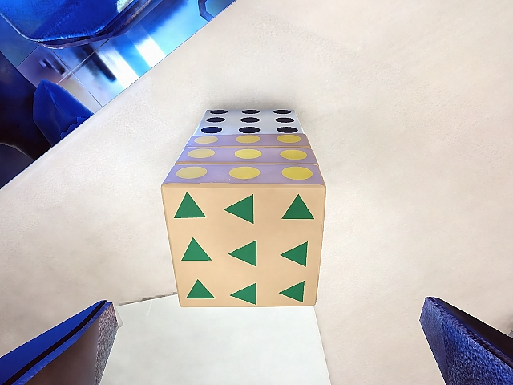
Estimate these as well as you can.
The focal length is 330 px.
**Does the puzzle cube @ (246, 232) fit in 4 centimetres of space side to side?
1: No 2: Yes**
1: No

